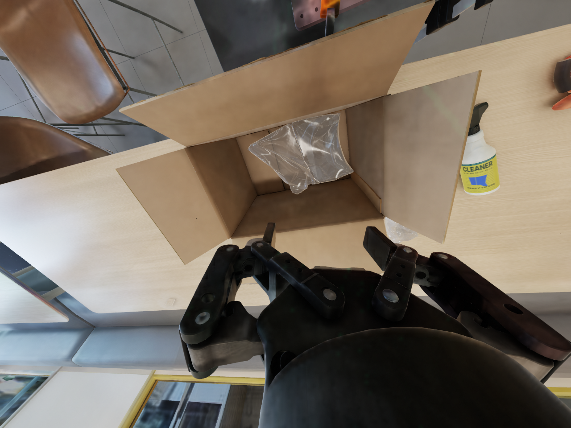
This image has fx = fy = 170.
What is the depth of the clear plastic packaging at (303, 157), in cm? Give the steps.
Real size ≈ 16.8 cm
Endpoints: (290, 123), (314, 184)
Apparent size = √((314 − 290)² + (184 − 123)²) = 66 px
Depth = focal length × real size ÷ apparent size = 170 × 16.8 ÷ 66 = 43.3 cm
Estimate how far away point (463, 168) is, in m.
0.468
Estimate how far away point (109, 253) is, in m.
0.850
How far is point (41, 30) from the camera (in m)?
0.657
